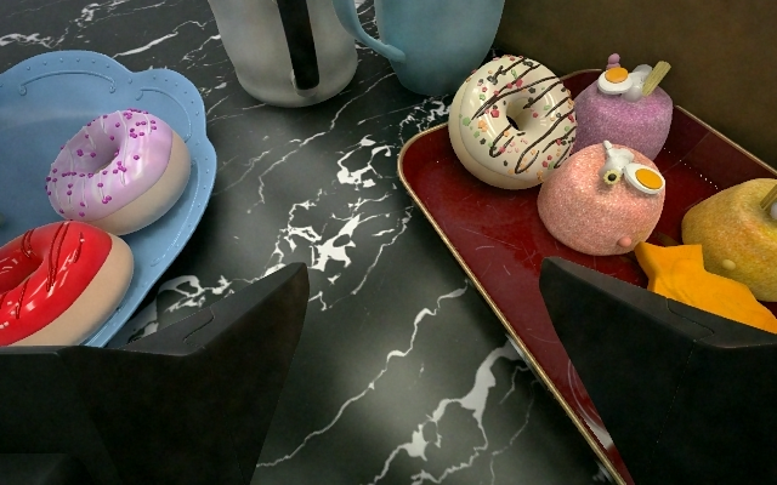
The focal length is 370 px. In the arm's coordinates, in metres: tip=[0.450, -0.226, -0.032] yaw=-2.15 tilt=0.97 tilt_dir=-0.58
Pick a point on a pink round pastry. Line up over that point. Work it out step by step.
Pink round pastry: pixel (625, 201)
Going straight down, the gripper lands at: (416, 340)
Error right in the picture ≈ 0.093 m
Error up in the picture ≈ 0.050 m
Picture right, in the arm's axes = (cos(yaw), sin(yaw)) = (cos(-2.15), sin(-2.15)) = (-0.547, -0.837)
Picture up, in the arm's axes = (-sin(yaw), cos(yaw)) = (0.837, -0.547)
Move = error right × picture right + error up × picture up = 0.093 × (-0.547, -0.837) + 0.050 × (0.837, -0.547) = (-0.009, -0.105) m
New position = tip + move = (0.450, -0.226) + (-0.009, -0.105) = (0.441, -0.331) m
Distance to move = √((-0.009)² + (-0.105)²) = 0.105 m
Lined up already (within 0.02 m)? 0.105 ≥ 0.02, so no
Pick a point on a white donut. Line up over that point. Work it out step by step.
White donut: pixel (510, 147)
Going straight down, the gripper lands at: (416, 340)
Error right in the picture ≈ 0.048 m
Error up in the picture ≈ 0.083 m
Picture right, in the arm's axes = (cos(yaw), sin(yaw)) = (cos(-2.15), sin(-2.15)) = (-0.547, -0.837)
Picture up, in the arm's axes = (-sin(yaw), cos(yaw)) = (0.837, -0.547)
Move = error right × picture right + error up × picture up = 0.048 × (-0.547, -0.837) + 0.083 × (0.837, -0.547) = (0.043, -0.086) m
New position = tip + move = (0.450, -0.226) + (0.043, -0.086) = (0.493, -0.312) m
Distance to move = √(0.043² + (-0.086)²) = 0.096 m
Lined up already (within 0.02 m)? 0.096 ≥ 0.02, so no
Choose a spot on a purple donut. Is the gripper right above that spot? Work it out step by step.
Purple donut: pixel (152, 172)
Going straight down, the gripper lands at: (416, 340)
Error right in the picture ≈ -0.123 m
Error up in the picture ≈ 0.071 m
Picture right, in the arm's axes = (cos(yaw), sin(yaw)) = (cos(-2.15), sin(-2.15)) = (-0.547, -0.837)
Picture up, in the arm's axes = (-sin(yaw), cos(yaw)) = (0.837, -0.547)
Move = error right × picture right + error up × picture up = -0.123 × (-0.547, -0.837) + 0.071 × (0.837, -0.547) = (0.127, 0.064) m
New position = tip + move = (0.450, -0.226) + (0.127, 0.064) = (0.577, -0.162) m
Distance to move = √(0.127² + 0.064²) = 0.142 m
Lined up (within 0.02 m)? 0.142 ≥ 0.02, so no
